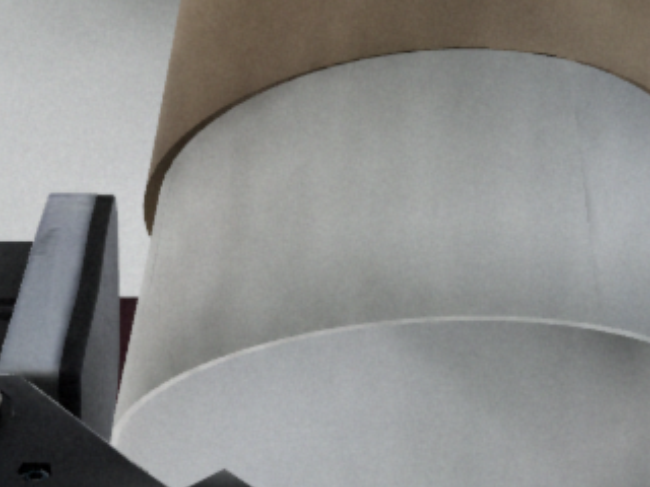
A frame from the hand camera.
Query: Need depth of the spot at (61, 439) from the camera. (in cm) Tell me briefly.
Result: The camera is 10.8 centimetres from the spot at (61, 439).
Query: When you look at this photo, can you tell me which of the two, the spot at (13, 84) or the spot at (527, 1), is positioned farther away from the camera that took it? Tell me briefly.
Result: The spot at (13, 84) is farther.
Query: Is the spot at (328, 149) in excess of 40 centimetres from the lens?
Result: no
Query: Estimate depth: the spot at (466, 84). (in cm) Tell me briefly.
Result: 16.2 centimetres.
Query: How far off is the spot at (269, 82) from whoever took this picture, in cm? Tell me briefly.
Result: The spot at (269, 82) sits about 16.9 centimetres away.
